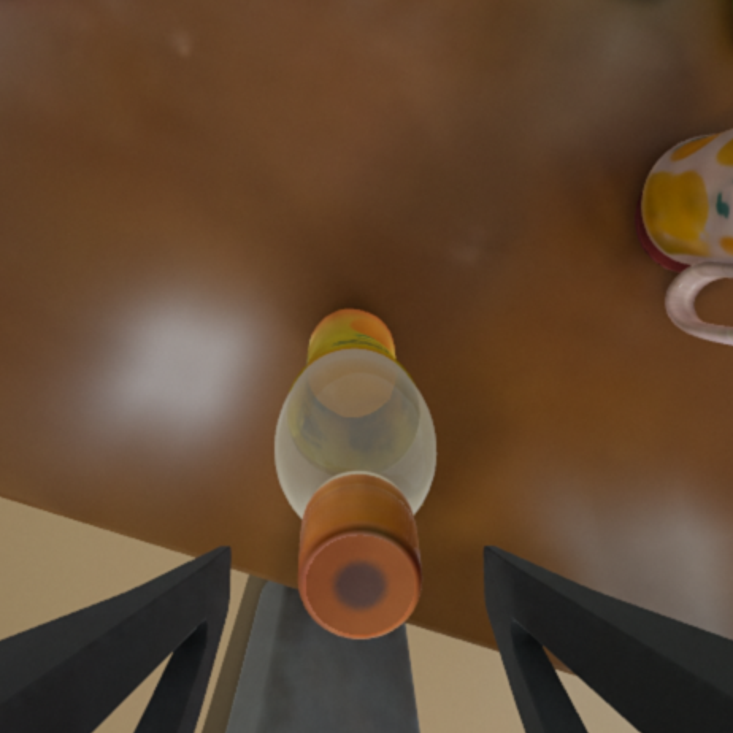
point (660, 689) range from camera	0.056 m
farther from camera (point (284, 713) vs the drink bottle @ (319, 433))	Point (284, 713)
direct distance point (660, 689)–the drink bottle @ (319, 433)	0.092 m
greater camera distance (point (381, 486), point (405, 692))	Point (405, 692)
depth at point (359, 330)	0.224 m
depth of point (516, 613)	0.092 m
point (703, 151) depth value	0.209 m
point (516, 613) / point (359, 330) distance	0.157 m
